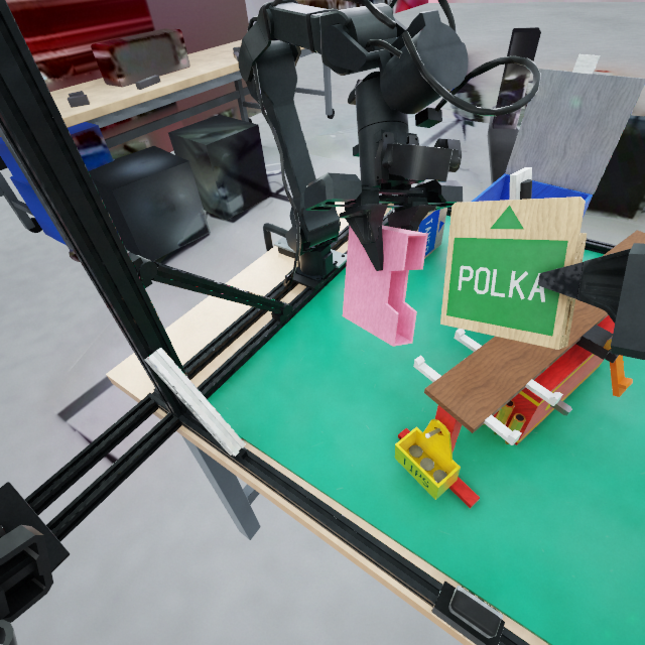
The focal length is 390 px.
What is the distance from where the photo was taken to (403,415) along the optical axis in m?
0.563

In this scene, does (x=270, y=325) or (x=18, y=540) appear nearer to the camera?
(x=18, y=540)

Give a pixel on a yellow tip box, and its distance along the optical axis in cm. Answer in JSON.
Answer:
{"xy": [439, 448], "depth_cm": 44.9}

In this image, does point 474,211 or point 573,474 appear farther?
point 573,474

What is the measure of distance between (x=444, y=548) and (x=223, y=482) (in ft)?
2.171

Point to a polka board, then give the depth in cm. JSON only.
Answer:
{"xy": [483, 242], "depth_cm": 35.4}

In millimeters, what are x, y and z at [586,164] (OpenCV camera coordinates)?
(461, -276, 689)

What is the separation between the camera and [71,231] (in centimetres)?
35.6

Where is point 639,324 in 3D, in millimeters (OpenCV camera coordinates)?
(168, 1, 208)

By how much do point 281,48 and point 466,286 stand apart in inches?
19.16

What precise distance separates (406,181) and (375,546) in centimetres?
40.4

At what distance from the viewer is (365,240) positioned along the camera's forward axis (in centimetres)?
45.3

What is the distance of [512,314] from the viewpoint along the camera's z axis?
34.2 centimetres

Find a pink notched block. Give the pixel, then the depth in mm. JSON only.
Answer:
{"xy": [372, 292], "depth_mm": 476}

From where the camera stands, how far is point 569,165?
705mm

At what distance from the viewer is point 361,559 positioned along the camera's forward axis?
1.445ft

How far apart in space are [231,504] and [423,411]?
2.309ft

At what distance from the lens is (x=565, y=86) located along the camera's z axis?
0.665 m

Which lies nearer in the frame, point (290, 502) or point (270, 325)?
point (290, 502)

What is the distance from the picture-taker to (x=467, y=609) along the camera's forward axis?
0.362m
